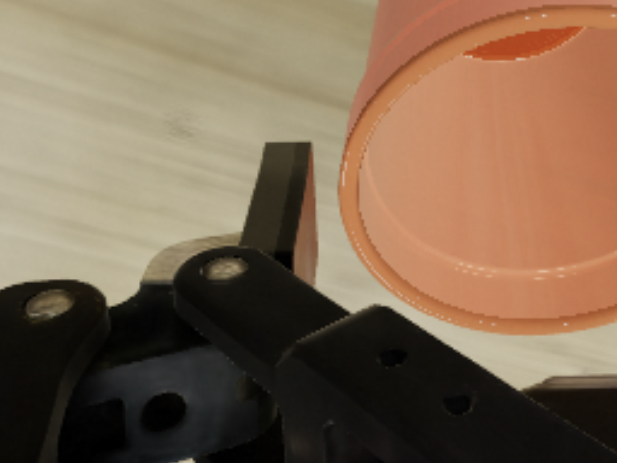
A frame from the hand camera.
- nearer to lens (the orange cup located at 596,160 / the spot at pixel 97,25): orange cup located at 596,160
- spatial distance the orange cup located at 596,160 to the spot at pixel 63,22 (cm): 13
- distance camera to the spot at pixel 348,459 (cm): 10
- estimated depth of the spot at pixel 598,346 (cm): 32
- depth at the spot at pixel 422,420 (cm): 8
